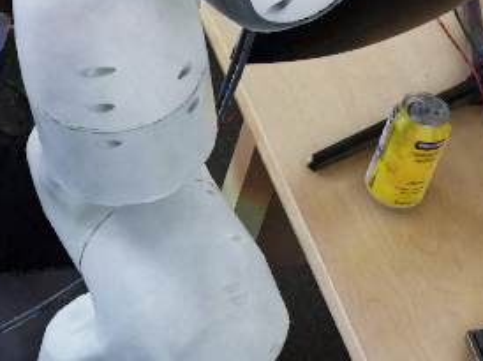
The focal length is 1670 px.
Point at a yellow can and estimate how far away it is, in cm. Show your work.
Location: (402, 185)
Opposite edges: (387, 205), (431, 94)
Span in the image = √((431 - 387)² + (205 - 94)²) = 119 px
Physical span ≈ 13.0 cm
Distance from the camera = focal length · physical span / span in the image = 1670 · 13.0 / 119 = 182.4 cm
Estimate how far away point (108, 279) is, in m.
1.099
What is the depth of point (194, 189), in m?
1.128
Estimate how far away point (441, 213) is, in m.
1.813
